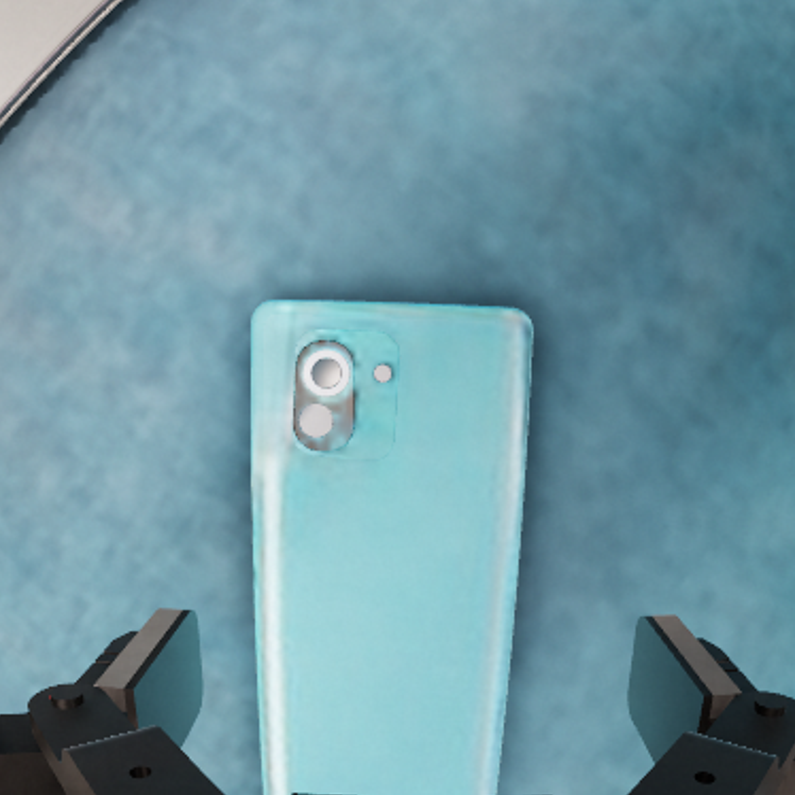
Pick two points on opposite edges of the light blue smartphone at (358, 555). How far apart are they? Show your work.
Real span: about 7.3 cm
Opposite edges: (253, 555), (518, 555)
Span in pixels = 518 - 253 = 265 px
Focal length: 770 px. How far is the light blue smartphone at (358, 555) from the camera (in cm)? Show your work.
Distance = focal length * real span / span in pixels = 770 * 7.3 / 265 = 21.2 cm
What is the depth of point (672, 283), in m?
0.204
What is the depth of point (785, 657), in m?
0.220
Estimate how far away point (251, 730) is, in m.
0.229
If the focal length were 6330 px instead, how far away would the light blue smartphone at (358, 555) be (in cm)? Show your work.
Distance = focal length * real span / span in pixels = 6330 * 7.3 / 265 = 174.4 cm
